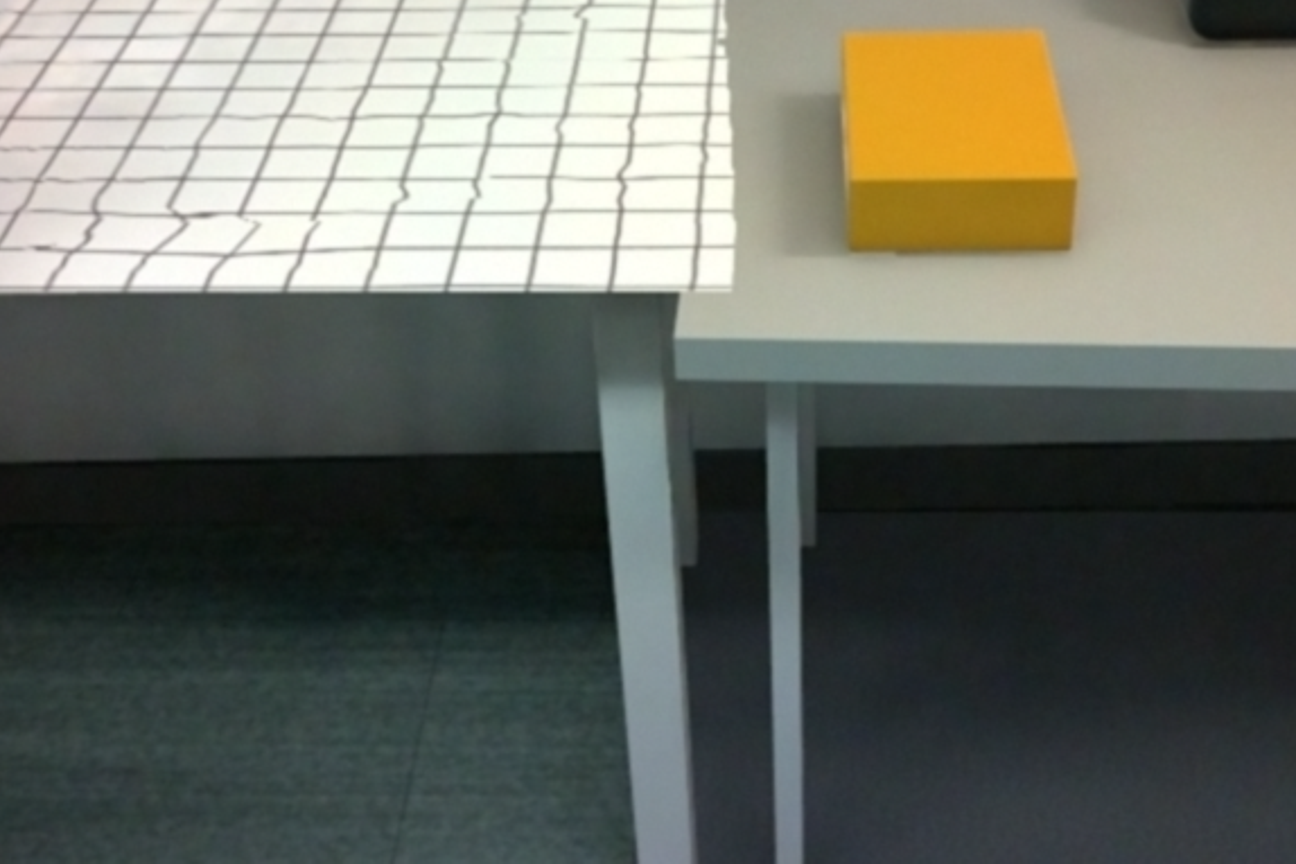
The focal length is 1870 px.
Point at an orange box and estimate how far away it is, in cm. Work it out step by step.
Pixel: (953, 183)
Edge pixels: (844, 142), (1067, 139)
Size in the image = sqrt((1067 - 844)^2 + (142 - 139)^2) = 223 px
Actual size: about 13.1 cm
Distance from the camera = focal length * actual size / size in the image = 1870 * 13.1 / 223 = 109.9 cm
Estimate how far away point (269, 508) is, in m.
2.026
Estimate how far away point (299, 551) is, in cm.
199.1
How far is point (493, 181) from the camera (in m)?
1.180
